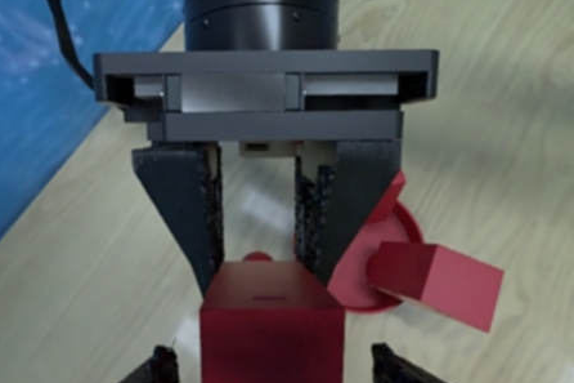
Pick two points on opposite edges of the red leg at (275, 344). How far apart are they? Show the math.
Physical size ≈ 3.5 cm
Edges: (199, 344), (344, 344)
Apparent size = 344 − 199 = 145 px
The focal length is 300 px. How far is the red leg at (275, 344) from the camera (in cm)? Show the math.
Distance from the camera = focal length × physical size / apparent size = 300 × 3.5 / 145 = 7.2 cm
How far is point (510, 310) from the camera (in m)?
0.233
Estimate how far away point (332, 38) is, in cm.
9.7
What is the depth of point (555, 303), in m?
0.230
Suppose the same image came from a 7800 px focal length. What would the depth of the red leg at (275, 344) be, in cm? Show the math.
Distance from the camera = focal length × physical size / apparent size = 7800 × 3.5 / 145 = 188.3 cm
